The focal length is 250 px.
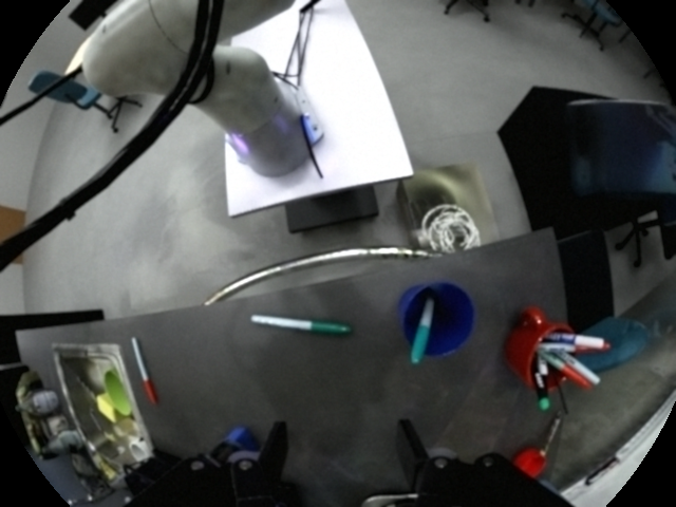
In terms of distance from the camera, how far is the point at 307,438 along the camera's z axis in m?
0.33

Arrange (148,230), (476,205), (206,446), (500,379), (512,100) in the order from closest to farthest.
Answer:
(500,379), (206,446), (476,205), (512,100), (148,230)

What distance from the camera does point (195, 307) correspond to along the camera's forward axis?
370mm

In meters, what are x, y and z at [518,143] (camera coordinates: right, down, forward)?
(0.940, -0.576, 1.005)

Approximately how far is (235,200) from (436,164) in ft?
3.56

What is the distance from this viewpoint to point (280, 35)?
19.97 inches

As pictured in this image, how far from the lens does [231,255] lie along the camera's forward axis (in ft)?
4.25

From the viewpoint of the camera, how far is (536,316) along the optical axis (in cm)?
25.0

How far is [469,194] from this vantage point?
3.044 ft

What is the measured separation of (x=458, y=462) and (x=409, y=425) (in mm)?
35

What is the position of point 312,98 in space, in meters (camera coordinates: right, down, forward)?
(-0.055, -0.330, 0.471)

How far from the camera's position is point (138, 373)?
1.244ft

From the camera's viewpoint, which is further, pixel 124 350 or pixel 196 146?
pixel 196 146

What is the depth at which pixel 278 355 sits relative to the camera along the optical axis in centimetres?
34.6

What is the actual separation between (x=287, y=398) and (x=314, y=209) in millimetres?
898

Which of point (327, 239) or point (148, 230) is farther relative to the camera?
point (148, 230)

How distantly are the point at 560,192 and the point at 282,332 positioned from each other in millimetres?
1222
